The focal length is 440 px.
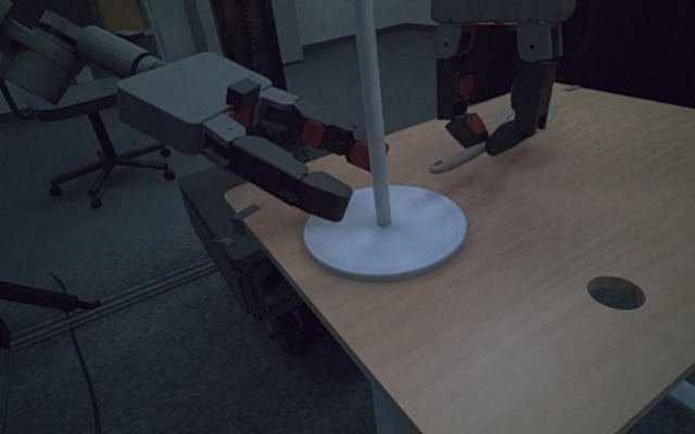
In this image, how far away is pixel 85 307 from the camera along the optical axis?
1.43 meters

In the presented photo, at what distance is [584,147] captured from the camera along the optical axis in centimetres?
72.2

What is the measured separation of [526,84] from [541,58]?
0.114ft

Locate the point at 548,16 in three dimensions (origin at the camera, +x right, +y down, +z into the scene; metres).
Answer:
(0.232, -0.231, 0.511)

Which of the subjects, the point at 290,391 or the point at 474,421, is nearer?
the point at 474,421

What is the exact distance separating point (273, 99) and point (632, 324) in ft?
1.56

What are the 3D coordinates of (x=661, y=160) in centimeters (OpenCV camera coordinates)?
(46.6, -8.4, 65.7)

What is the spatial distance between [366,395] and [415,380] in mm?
759

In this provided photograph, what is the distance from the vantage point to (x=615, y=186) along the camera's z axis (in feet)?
2.00

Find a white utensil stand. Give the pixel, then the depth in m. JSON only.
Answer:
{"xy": [353, 250], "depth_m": 0.530}

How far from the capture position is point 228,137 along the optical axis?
1.612 ft

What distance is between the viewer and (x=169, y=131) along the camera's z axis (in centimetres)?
50.4

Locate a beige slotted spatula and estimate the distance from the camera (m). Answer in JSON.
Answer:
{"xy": [466, 154], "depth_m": 0.593}

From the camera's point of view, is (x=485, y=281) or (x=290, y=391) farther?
(x=290, y=391)

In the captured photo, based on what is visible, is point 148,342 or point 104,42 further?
point 148,342

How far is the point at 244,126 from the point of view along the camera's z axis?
1.940ft

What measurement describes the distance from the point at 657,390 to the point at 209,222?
0.91 metres

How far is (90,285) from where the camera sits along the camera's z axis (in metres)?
1.59

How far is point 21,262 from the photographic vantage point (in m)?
1.78
